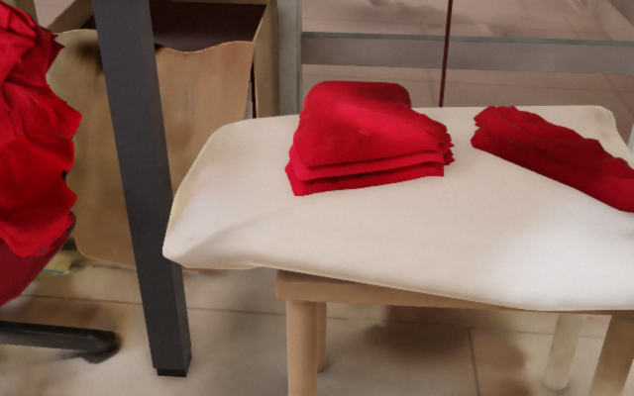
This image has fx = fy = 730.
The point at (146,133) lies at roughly 0.95 m from the camera.
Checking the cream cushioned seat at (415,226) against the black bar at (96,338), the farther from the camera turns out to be the black bar.
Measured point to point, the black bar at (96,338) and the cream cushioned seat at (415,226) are 0.72 m apart.
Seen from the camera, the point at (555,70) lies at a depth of 1.45 m.
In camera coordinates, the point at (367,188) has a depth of 0.79 m.
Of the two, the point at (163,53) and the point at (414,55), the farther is the point at (414,55).
